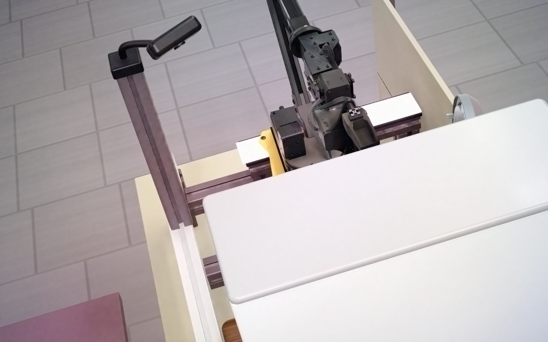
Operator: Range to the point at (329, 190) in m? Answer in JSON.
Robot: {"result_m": 0.851}
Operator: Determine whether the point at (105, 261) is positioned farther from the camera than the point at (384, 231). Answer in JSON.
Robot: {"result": true}
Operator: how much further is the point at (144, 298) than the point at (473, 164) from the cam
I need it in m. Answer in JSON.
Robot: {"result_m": 1.682}
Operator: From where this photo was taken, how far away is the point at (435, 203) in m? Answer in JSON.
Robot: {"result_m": 0.818}
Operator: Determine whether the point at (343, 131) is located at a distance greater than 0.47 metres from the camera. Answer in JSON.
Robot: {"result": true}
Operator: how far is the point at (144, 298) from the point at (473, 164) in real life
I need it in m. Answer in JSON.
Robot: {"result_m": 1.823}
